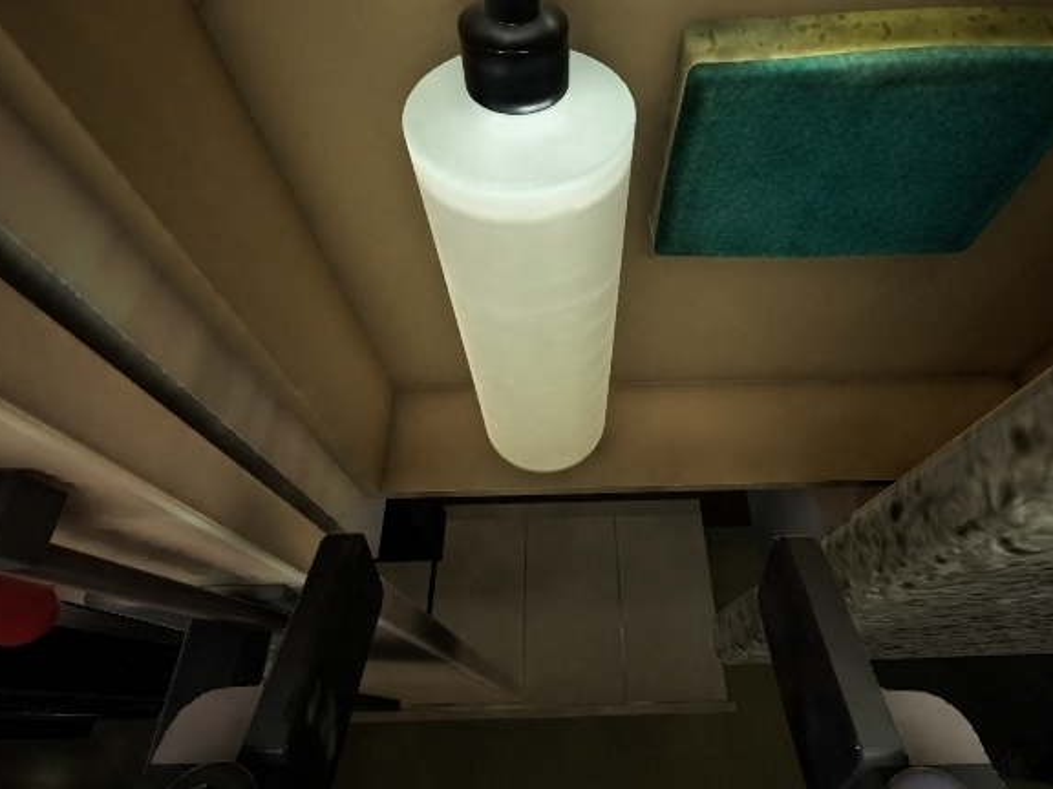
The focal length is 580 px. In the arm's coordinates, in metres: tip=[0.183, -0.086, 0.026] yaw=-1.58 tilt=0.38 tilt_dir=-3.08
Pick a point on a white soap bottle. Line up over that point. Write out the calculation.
White soap bottle: pixel (538, 249)
Where the gripper would land: (563, 246)
Offset right in the picture ≈ -0.007 m
Offset up in the picture ≈ 0.000 m
Picture right, in the arm's axes = (cos(yaw), sin(yaw)) = (cos(-1.58), sin(-1.58)) = (-0.009, -1.000)
Picture up, in the arm's axes = (-sin(yaw), cos(yaw)) = (1.000, -0.009)
Move = offset right × picture right + offset up × picture up = -0.007 × (-0.009, -1.000) + 0.000 × (1.000, -0.009) = (0.000, 0.007) m
Target = tip + move = (0.183, -0.086) + (0.000, 0.007) = (0.183, -0.079) m
Distance to move = √(0.000² + 0.007²) = 0.007 m
Lined up to begin with (within 0.02 m)? 0.007 < 0.02, so yes
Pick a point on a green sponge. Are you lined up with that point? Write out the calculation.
Green sponge: pixel (737, 148)
Where the gripper would land: (563, 246)
Offset right in the picture ≈ 0.054 m
Offset up in the picture ≈ -0.001 m
Picture right, in the arm's axes = (cos(yaw), sin(yaw)) = (cos(-1.58), sin(-1.58)) = (-0.009, -1.000)
Picture up, in the arm's axes = (-sin(yaw), cos(yaw)) = (1.000, -0.009)
Move = offset right × picture right + offset up × picture up = 0.054 × (-0.009, -1.000) + (-0.001) × (1.000, -0.009) = (-0.001, -0.054) m
Target = tip + move = (0.183, -0.086) + (-0.001, -0.054) = (0.182, -0.140) m
Distance to move = √((-0.001)² + (-0.054)²) = 0.054 m
Lined up (within 0.02 m)? 0.054 ≥ 0.02, so no
